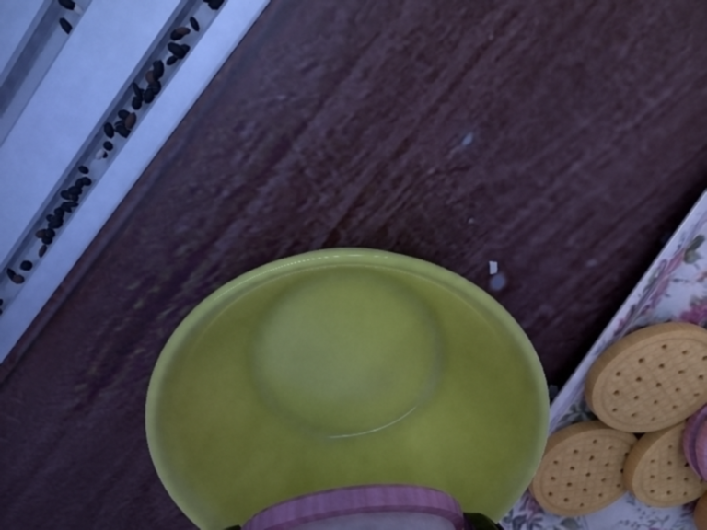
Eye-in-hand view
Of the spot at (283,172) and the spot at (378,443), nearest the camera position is the spot at (283,172).
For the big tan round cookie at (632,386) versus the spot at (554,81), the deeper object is the big tan round cookie at (632,386).
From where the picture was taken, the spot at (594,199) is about 148 millimeters away.
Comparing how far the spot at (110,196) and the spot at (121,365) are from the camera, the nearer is the spot at (110,196).
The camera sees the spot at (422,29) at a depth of 129 millimeters.
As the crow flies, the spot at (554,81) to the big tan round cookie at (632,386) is 116 millimeters.
